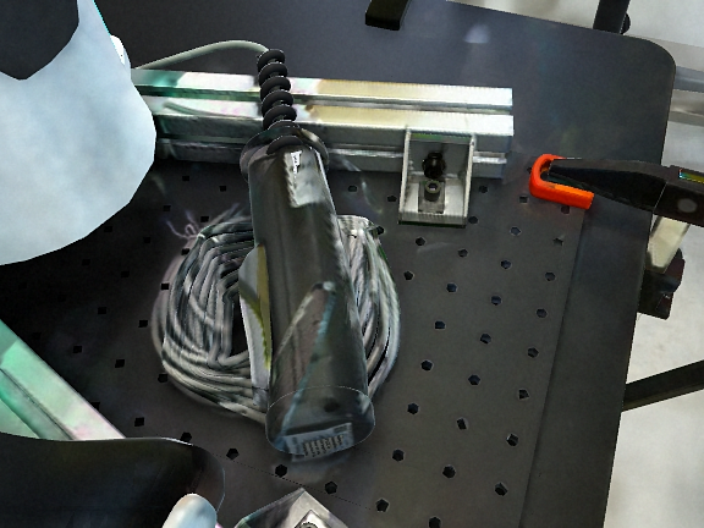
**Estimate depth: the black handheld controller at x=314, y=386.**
Around 31.9 cm.

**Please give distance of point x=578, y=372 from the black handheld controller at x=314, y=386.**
15.4 cm or so.

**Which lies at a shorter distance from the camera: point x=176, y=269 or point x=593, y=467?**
Point x=593, y=467 is nearer.

